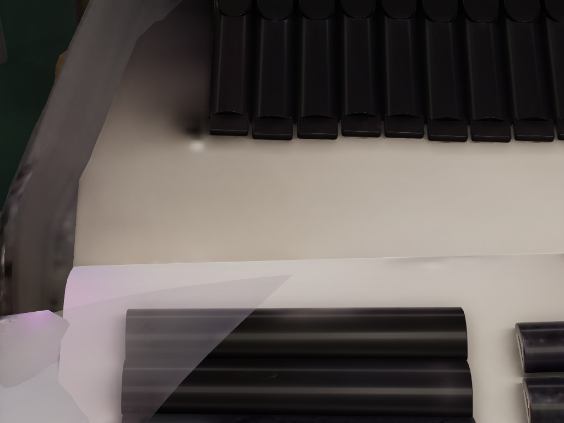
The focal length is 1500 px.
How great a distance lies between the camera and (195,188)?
793 millimetres

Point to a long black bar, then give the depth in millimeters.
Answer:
(251, 387), 549 millimeters

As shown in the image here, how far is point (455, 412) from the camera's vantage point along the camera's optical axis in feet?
1.807

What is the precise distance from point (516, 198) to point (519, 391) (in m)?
0.247

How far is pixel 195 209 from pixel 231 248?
3.2 cm

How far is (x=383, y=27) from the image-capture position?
0.863 metres

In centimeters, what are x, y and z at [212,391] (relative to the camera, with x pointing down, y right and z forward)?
(6.6, -2.5, 54.8)

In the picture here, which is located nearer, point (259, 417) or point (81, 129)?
point (259, 417)

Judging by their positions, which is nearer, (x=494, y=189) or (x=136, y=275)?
(x=136, y=275)

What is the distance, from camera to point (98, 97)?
0.823m

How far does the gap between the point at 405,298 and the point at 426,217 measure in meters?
0.203

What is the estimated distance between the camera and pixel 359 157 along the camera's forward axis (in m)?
0.810

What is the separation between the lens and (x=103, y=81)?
0.830 meters

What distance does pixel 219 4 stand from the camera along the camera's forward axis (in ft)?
2.834

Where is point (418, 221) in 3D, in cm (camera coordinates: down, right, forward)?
(0.5, 7.1, 78.5)

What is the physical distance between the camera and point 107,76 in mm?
834

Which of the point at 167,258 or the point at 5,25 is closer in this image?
the point at 167,258

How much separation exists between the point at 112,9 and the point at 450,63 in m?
0.193
